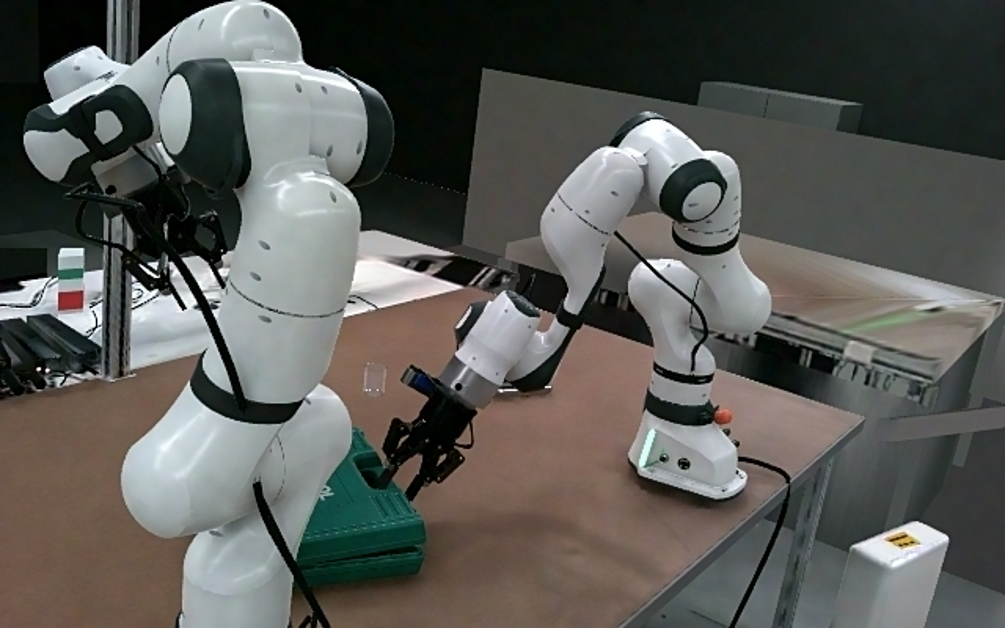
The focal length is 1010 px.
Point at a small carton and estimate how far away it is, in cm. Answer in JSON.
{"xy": [69, 289], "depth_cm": 236.8}
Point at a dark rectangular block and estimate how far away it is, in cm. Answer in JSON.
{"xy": [16, 330], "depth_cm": 214.9}
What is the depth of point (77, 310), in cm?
239.5
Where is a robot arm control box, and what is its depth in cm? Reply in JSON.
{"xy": [889, 570], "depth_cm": 192.0}
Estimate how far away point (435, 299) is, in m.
2.850
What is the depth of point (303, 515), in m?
1.028
